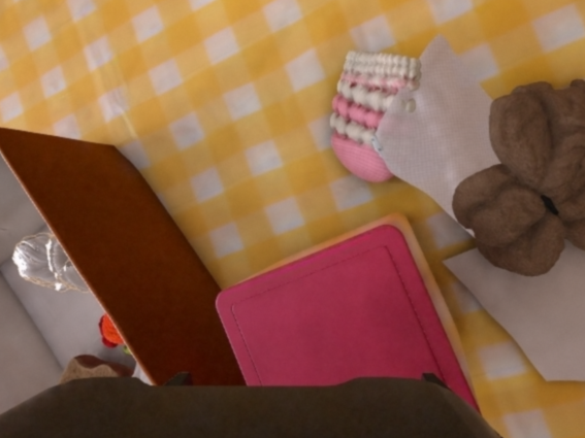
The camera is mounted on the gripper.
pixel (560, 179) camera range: 198 millimeters.
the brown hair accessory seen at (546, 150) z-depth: 201 millimeters.
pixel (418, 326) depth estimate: 175 millimeters.
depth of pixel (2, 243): 390 millimeters.
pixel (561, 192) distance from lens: 201 millimeters.
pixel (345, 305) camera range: 187 millimeters.
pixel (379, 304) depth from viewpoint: 181 millimeters.
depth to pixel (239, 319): 209 millimeters.
